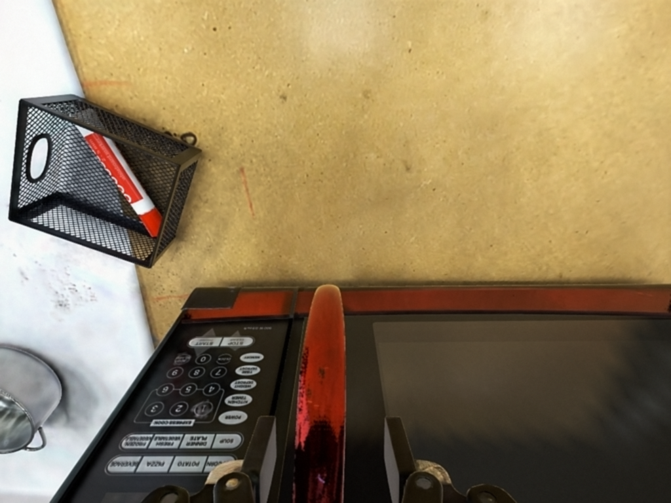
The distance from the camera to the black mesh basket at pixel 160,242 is 12.1 inches.
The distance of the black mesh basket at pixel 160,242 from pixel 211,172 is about 3.1 inches.
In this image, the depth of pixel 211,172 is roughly 13.0 inches.
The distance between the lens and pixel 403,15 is 10.8 inches.
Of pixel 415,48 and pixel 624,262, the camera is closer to pixel 415,48.
